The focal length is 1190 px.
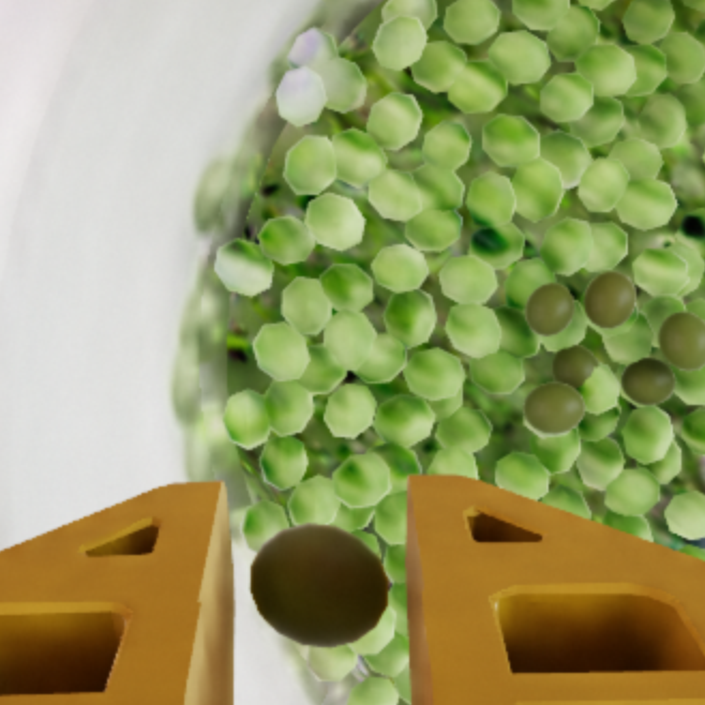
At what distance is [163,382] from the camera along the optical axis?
0.734ft

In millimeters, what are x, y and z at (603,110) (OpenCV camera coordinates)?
(49, -47, 231)

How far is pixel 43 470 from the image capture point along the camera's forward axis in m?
0.16

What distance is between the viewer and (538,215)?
0.23 meters

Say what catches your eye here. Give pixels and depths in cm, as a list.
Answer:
- dark round pea [331,596]: 9.0 cm

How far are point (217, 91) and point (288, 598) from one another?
138 mm

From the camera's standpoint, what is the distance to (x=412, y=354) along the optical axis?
239 mm

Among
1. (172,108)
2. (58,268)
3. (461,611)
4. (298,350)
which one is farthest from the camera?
(298,350)

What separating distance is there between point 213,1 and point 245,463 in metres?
0.10

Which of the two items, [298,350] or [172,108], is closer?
[172,108]

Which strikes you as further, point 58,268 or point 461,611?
point 58,268

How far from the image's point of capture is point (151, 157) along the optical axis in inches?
7.35

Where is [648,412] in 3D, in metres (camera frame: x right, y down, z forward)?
(0.057, 0.011, 0.232)

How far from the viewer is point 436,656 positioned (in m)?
0.07

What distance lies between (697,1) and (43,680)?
199 mm

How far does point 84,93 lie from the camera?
0.15 meters

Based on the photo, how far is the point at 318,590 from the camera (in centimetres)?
9.0

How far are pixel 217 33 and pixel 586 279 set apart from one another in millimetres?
92
